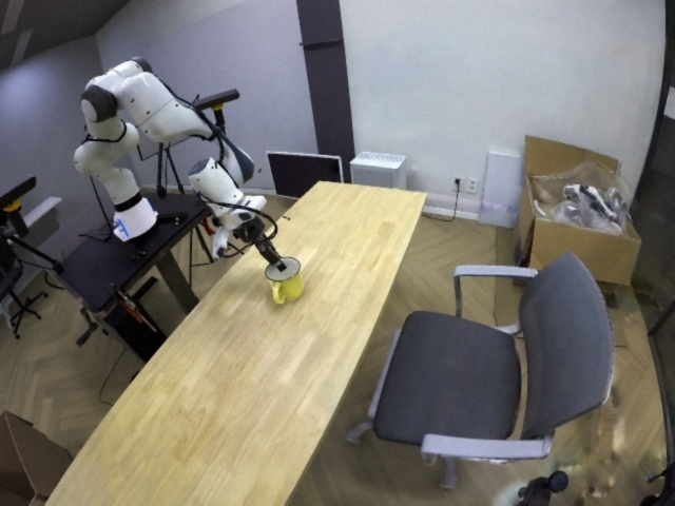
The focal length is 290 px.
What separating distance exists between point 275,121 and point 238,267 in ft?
6.01

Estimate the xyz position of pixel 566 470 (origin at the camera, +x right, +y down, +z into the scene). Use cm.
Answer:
(97.6, 92.7, 71.4)

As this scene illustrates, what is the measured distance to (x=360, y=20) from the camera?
1542mm

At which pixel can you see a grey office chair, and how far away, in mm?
[447, 413], 689 mm

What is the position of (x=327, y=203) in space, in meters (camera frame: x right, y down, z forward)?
(-0.041, -0.199, 1.176)

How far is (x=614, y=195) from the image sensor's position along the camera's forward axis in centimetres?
122.4

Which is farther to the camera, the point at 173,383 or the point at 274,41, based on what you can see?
the point at 274,41

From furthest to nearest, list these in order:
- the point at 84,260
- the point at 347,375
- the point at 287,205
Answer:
the point at 287,205 → the point at 84,260 → the point at 347,375

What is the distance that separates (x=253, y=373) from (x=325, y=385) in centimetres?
17.1

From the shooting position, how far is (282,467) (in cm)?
44.2

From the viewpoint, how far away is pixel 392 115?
6.317 ft

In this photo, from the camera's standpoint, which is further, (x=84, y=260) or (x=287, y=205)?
(x=287, y=205)

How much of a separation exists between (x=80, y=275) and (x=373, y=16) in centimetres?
217.7

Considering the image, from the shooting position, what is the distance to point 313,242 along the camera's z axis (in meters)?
0.98

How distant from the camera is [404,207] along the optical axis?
1.10 meters

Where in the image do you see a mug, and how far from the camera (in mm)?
[290,289], 753 mm

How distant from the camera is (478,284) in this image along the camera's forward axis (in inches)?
64.66

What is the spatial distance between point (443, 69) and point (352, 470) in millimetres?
2263

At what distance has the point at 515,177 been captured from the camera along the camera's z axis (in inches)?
69.88
